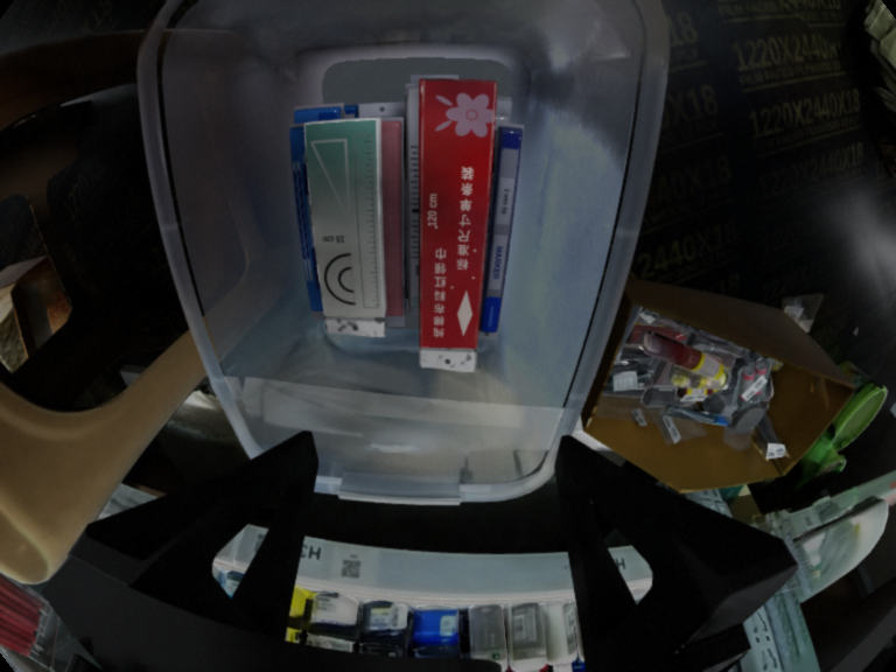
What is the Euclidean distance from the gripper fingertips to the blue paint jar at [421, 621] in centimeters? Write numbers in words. Thirty-five centimetres
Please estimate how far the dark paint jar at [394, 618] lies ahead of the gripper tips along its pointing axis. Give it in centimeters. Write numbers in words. Eight centimetres
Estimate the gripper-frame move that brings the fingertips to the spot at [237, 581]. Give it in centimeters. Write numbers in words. Left twenty-three centimetres, then down thirty centimetres, then forward eight centimetres
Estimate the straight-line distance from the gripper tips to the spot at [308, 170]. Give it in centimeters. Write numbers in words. Twenty-seven centimetres
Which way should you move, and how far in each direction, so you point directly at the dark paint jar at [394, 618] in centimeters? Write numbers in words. Left five centimetres, then down thirty-three centimetres
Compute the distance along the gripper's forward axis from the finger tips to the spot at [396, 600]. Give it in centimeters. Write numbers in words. Ten centimetres
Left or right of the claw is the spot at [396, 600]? Left
